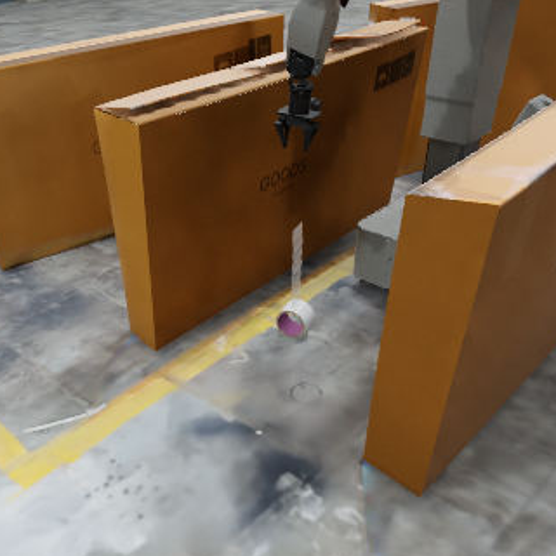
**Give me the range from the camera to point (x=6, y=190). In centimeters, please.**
234 cm

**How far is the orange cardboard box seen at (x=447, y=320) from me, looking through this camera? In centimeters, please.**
129 cm

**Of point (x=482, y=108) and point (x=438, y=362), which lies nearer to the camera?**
point (x=438, y=362)

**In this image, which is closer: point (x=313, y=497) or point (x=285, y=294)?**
point (x=313, y=497)

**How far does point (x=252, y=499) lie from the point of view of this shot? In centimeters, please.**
149 cm

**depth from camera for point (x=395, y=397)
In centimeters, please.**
146 cm

